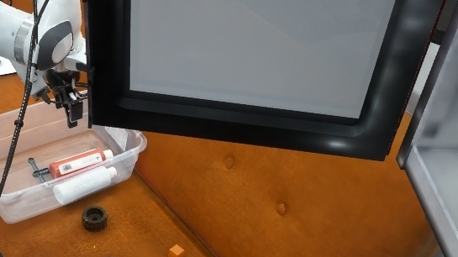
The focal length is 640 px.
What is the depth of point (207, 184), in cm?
143.6
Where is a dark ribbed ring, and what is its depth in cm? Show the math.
Pixel: (98, 223)
Endpoints: (94, 205), (94, 232)
Size in the image = 232 − 205 = 27 px
True size ≈ 6.5 cm
Distance = focal length × true size ÷ size in the image = 640 × 6.5 ÷ 27 = 154.1 cm
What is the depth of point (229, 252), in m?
1.412
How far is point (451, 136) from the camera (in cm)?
73.9
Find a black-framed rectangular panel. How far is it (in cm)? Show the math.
Pixel: (285, 12)
Endpoints: (84, 14), (426, 53)
Size in the image = √((426 − 84)² + (53 − 14)²) = 344 px
True size ≈ 37.1 cm
Distance = focal length × true size ÷ size in the image = 640 × 37.1 ÷ 344 = 69.0 cm
